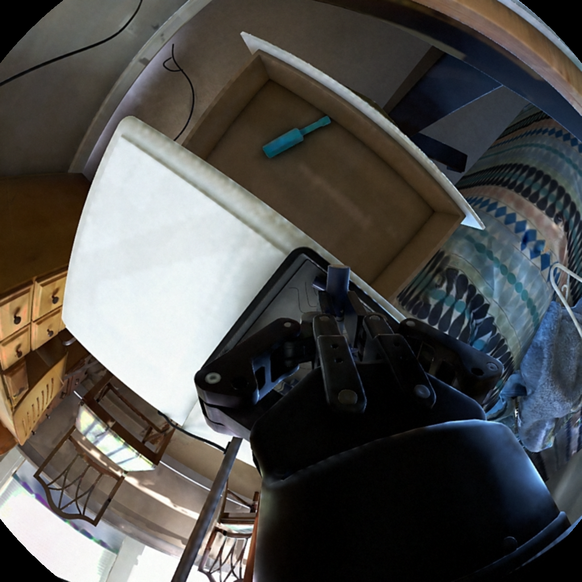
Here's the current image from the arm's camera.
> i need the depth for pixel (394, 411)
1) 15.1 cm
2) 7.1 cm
2
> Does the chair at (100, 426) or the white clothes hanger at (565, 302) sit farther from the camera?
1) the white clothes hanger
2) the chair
2
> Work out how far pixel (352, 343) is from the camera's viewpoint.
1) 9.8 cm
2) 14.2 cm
2
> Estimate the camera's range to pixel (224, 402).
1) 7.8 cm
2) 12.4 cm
1
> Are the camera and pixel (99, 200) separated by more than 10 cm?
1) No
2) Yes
2
